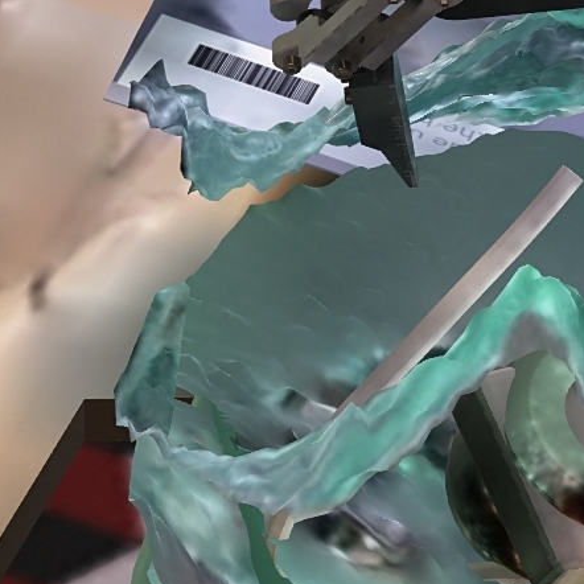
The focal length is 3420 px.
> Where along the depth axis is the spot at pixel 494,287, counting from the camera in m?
1.171 metres
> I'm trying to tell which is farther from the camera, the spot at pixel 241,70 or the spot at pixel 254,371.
the spot at pixel 241,70
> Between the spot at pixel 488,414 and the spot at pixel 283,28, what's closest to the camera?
the spot at pixel 488,414
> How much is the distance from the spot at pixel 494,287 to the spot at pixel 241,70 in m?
0.192 metres
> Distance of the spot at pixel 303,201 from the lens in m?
1.167 metres
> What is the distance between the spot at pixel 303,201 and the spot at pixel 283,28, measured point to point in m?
0.183 metres
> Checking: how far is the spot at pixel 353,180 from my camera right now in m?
1.186 metres
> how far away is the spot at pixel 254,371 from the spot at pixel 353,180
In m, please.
0.116 metres
